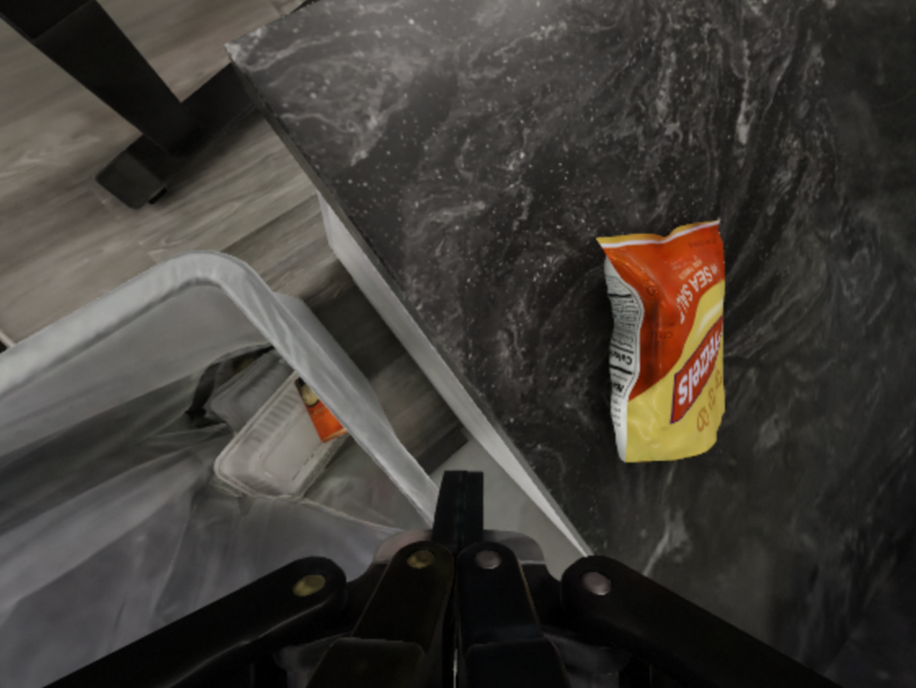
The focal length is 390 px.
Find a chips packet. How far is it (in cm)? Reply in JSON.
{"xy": [660, 407], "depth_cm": 20.7}
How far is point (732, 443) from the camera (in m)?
0.281
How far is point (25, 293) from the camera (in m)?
0.790
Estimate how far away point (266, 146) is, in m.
0.918
